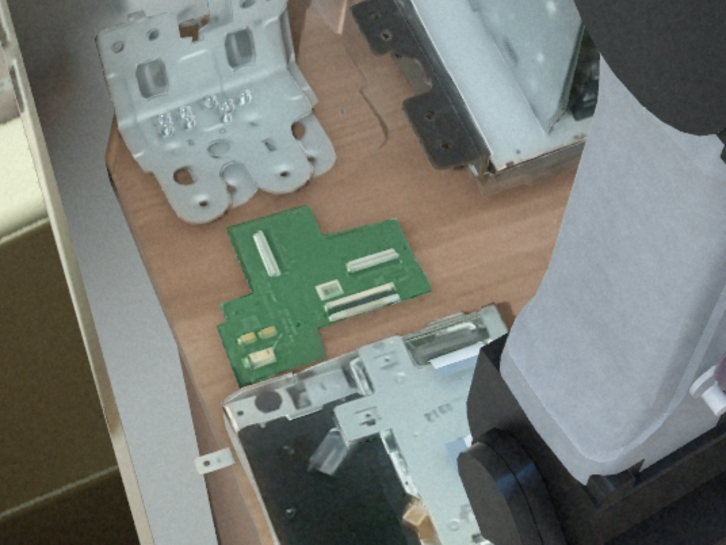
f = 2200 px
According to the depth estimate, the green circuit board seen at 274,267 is 114.2 cm from the camera.
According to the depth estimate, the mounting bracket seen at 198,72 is 121.3 cm from the camera.
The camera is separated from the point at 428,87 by 121.4 cm.
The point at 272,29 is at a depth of 121.5 cm.
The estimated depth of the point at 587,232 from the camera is 57.4 cm.
